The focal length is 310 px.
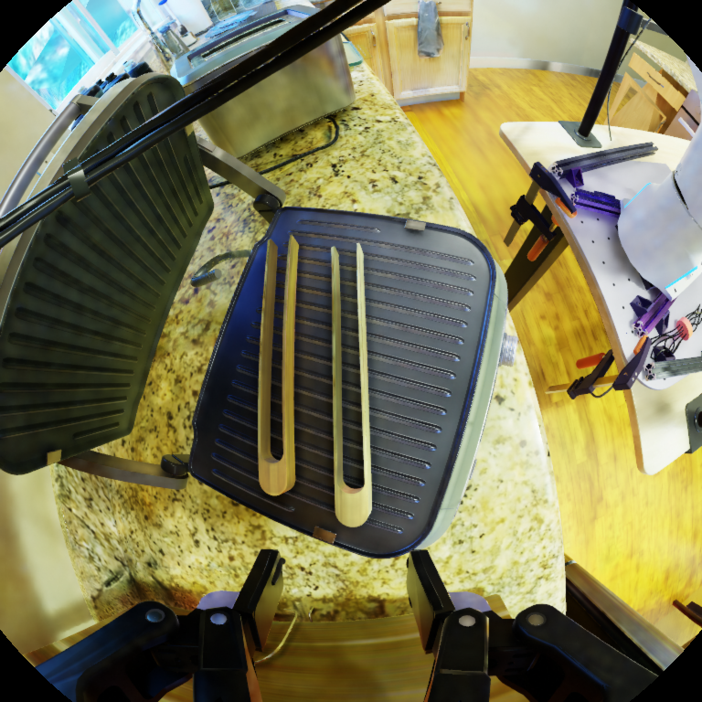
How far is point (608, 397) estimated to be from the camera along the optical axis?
1023 millimetres

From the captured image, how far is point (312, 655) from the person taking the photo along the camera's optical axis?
193 mm

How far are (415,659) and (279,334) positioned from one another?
0.322 metres

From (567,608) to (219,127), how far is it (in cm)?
92.5

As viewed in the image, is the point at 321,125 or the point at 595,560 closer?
the point at 321,125

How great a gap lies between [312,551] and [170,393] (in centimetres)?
27.5

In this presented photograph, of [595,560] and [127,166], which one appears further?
[595,560]

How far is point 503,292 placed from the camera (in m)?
0.250

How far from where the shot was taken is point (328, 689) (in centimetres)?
14.2

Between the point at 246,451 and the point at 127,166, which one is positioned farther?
the point at 246,451

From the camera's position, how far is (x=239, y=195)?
42.6cm

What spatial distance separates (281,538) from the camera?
1.007ft

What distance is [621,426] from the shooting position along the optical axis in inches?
38.63

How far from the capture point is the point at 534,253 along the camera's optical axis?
524mm

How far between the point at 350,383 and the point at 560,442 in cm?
122.4

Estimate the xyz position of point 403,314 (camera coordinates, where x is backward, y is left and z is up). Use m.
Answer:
(-0.248, -0.043, 0.029)

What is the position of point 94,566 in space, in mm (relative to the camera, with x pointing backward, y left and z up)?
(-266, 385, -323)

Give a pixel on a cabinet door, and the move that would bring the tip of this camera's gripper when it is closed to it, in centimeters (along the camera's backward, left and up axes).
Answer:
[402,30], offset (-86.2, -26.9, 174.4)
